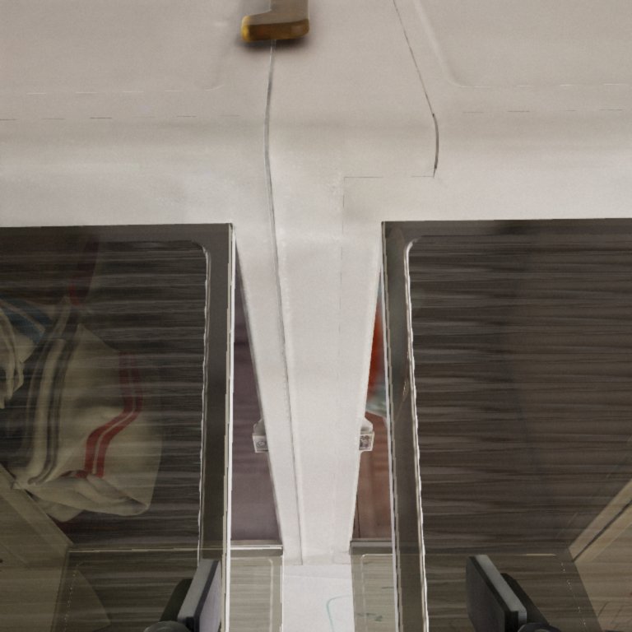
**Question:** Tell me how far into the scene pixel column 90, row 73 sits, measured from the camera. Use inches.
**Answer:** 9.5 inches

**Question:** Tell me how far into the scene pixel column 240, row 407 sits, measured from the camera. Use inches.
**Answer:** 26.1 inches

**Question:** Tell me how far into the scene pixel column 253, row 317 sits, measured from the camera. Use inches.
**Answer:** 10.5 inches

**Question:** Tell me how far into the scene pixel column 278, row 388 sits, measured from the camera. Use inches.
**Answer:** 12.3 inches

